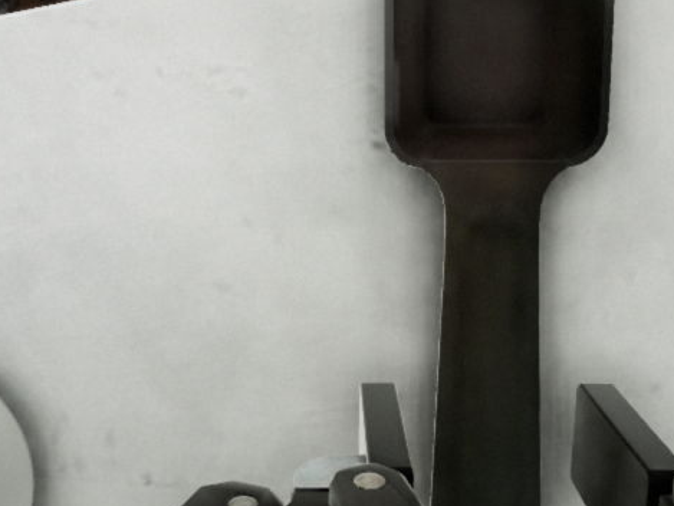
Which way, and how far, should the hand shift sideways to be centered on the spot at pixel <325, 61>?
A: right: 3 cm B: left: 3 cm
Answer: B
By how much should the gripper move forward to bring its tips level with the spot at pixel <28, 75>?
A: 4 cm B: 7 cm
Answer: A
You're trying to reach the spot at pixel <28, 75>. Move left or right?
A: right B: left
Answer: B
How far back from the lens is the black scoop @ <496, 128>?
A: 32 cm B: 18 cm C: 10 cm
Answer: B
Can you confirm the spot at pixel <97, 373> lies to the right of the end effector?
A: No B: Yes
Answer: A
Quick check: fingertips to the spot at pixel <325, 61>, along the approach axis, how far?
A: 5 cm B: 3 cm
Answer: B
Shift the hand to face the black scoop @ <496, 128>: how much over and up or down?
A: right: 1 cm / up: 6 cm B: right: 1 cm / down: 6 cm
Answer: A
